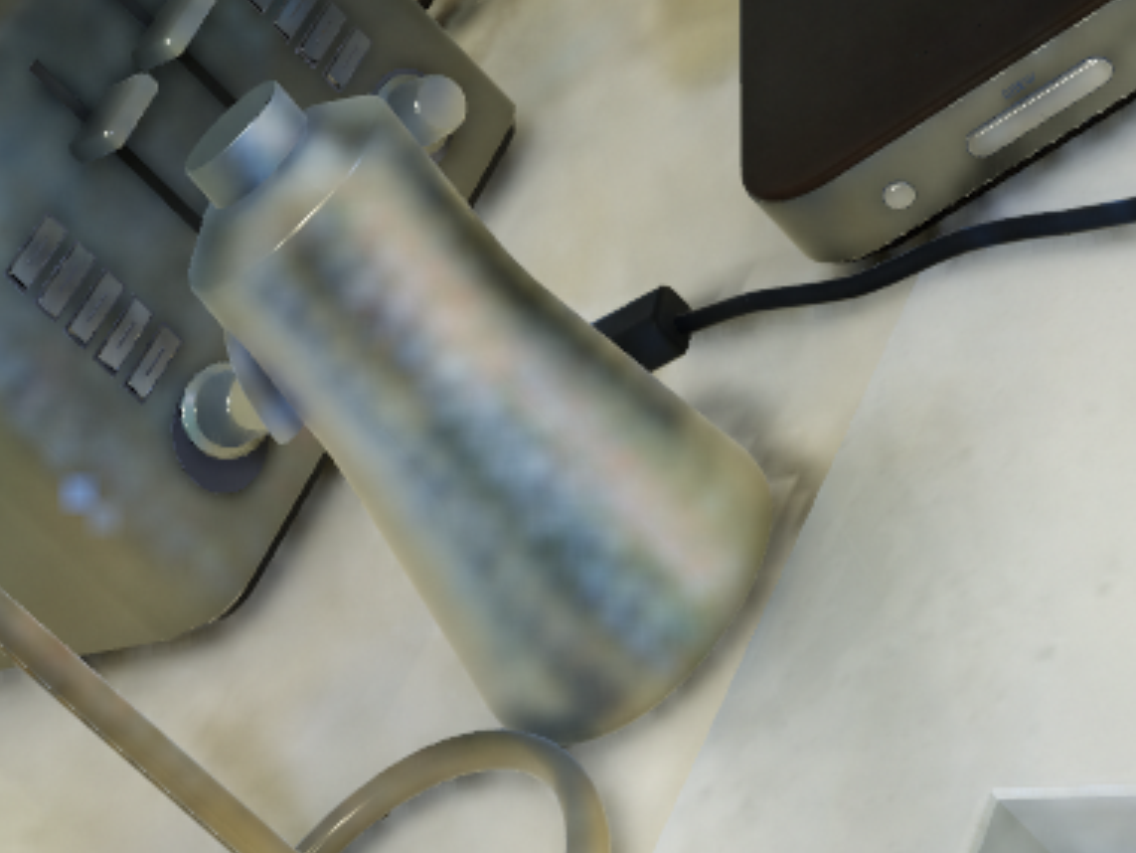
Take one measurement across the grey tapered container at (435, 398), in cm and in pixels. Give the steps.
Physical size ≈ 17.8 cm
Edges: (191, 153), (700, 663)
Apparent size = √((700 - 191)² + (663 - 153)²) = 721 px
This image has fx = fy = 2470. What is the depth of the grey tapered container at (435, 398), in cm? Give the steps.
Distance = focal length · physical size / apparent size = 2470 · 17.8 / 721 = 61.0 cm
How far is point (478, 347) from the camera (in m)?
0.609
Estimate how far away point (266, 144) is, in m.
0.610
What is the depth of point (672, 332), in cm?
73.7
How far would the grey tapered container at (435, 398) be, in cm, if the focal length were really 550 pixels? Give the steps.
Distance = focal length · physical size / apparent size = 550 · 17.8 / 721 = 13.6 cm
